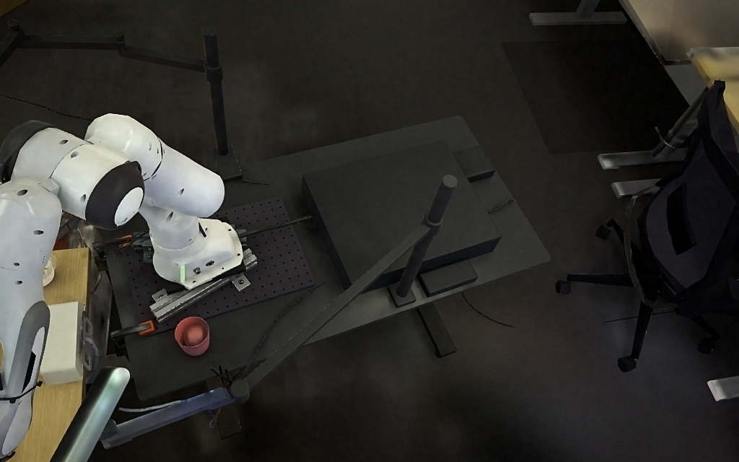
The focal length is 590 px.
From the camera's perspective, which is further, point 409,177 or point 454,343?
point 454,343

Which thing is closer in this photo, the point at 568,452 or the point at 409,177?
the point at 409,177

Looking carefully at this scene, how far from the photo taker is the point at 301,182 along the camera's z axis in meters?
1.788

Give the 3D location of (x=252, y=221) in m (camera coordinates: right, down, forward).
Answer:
(-0.331, -0.028, 1.677)

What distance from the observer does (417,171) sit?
1.761m

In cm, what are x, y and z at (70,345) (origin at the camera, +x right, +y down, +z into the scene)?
(-69.2, 26.4, 136.3)

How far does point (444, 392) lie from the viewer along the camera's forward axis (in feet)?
7.409

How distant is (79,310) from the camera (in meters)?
1.423

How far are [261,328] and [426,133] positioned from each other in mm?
869

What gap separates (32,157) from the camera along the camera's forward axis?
866 millimetres

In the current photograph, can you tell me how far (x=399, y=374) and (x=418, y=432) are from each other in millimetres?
226

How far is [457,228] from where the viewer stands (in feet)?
5.482

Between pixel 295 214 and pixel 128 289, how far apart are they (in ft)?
1.619

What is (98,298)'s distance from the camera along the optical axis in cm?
206.8

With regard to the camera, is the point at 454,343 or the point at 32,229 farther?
the point at 454,343

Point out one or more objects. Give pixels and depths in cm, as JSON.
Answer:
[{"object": "red cup", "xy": [200, 321], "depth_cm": 144.6}]

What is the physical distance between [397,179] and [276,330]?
0.563 meters

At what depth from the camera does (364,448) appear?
6.919 feet
